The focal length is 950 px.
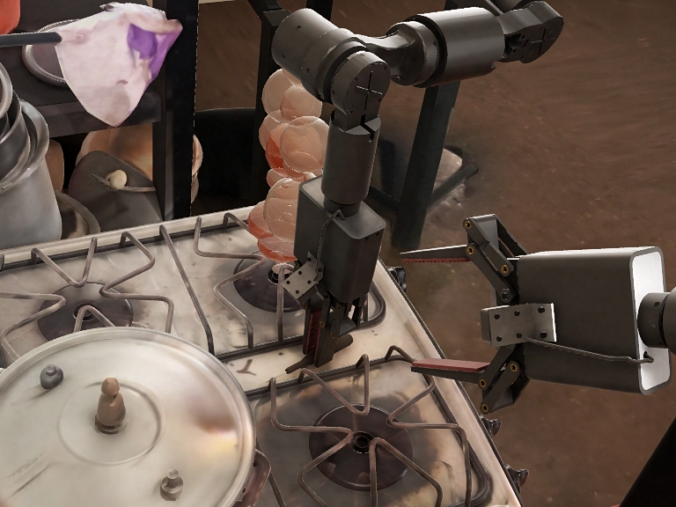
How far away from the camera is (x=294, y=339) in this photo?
43.99 inches

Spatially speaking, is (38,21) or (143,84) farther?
(38,21)

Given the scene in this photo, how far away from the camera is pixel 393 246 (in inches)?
103.62

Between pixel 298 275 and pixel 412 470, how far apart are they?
243mm

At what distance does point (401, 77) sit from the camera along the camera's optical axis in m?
0.931

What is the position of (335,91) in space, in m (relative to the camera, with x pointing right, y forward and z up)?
(-0.002, 0.834, 0.142)

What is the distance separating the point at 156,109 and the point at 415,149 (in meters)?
0.945

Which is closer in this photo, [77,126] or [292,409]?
[292,409]

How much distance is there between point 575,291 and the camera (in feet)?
2.157

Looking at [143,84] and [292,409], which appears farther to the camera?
[143,84]

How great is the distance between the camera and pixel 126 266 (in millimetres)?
1176

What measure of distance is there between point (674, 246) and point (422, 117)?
0.944 m

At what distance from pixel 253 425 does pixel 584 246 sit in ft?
6.716

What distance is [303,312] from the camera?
1.160 meters

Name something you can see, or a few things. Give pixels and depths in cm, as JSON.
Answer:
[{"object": "dark burner grate", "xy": [272, 387], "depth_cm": 102.0}, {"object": "brown lid knob", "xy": [114, 412], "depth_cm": 79.1}, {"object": "pressure cooker pot", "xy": [249, 495], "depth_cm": 81.4}]

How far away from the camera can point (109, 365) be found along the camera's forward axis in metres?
0.869

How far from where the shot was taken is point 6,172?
1361mm

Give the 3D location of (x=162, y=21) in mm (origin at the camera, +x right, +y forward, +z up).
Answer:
(-272, 1479, 360)
